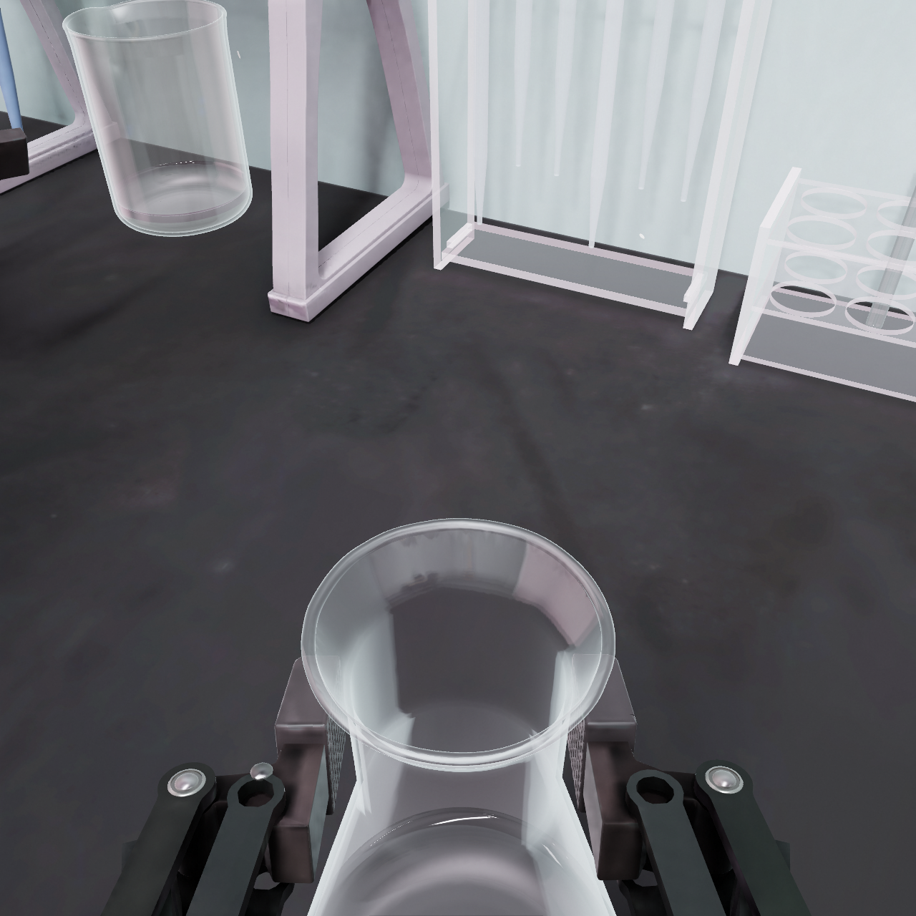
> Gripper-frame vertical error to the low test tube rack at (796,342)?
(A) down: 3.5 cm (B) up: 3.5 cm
A
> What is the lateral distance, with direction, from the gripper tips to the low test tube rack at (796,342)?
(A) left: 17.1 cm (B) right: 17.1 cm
B
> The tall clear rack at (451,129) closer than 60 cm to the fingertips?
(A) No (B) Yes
B
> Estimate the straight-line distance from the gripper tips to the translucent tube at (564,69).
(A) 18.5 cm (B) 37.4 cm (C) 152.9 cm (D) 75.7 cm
B
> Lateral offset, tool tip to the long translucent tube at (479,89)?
right: 1.2 cm
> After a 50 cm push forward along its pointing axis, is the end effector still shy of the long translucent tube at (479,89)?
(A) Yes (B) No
B
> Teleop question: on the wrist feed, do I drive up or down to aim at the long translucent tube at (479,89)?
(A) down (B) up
B
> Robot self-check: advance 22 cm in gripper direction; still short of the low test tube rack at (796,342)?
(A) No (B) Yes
B
